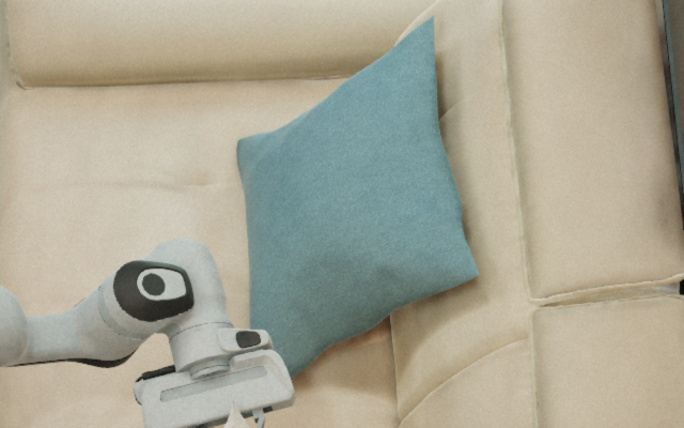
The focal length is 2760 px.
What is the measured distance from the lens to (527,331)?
3.709m

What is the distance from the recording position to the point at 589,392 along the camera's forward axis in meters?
3.624

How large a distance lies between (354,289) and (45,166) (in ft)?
1.992

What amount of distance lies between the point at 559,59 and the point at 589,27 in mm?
63

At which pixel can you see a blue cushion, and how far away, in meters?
(360, 246), 3.894 meters

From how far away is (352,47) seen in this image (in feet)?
14.041

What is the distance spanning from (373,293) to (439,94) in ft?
1.138

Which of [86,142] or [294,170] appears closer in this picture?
[294,170]

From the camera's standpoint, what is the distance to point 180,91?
4.317m

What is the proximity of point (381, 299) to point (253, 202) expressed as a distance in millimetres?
302

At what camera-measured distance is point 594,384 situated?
362.6 centimetres

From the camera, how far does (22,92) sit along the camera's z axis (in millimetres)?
4340

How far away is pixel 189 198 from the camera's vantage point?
4.222 m

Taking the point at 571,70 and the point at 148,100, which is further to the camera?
the point at 148,100

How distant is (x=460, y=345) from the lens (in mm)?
3876

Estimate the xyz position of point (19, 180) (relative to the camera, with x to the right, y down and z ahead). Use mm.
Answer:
(-498, -52, 4261)

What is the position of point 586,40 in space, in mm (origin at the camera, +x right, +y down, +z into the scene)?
(342, -243, 3865)

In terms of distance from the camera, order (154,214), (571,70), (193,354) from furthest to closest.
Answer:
(154,214) → (571,70) → (193,354)
